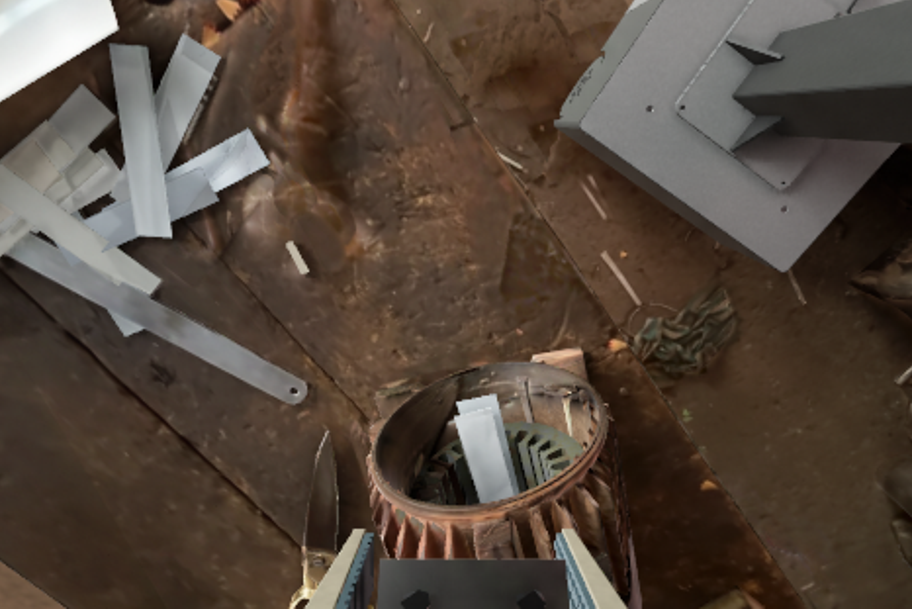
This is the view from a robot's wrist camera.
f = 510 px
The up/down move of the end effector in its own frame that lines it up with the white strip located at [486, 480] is 0.029 m down.
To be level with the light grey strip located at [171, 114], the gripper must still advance 0.127 m.
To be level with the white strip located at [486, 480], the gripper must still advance 0.153 m.
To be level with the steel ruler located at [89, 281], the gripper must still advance 0.163 m.
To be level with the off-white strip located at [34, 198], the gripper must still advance 0.141 m.
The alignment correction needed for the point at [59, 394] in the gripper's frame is 0.301 m left and 0.020 m up.
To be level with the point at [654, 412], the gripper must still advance 0.205 m.
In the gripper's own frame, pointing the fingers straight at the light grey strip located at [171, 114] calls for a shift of 0.180 m left and 0.206 m up.
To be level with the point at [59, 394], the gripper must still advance 0.196 m.
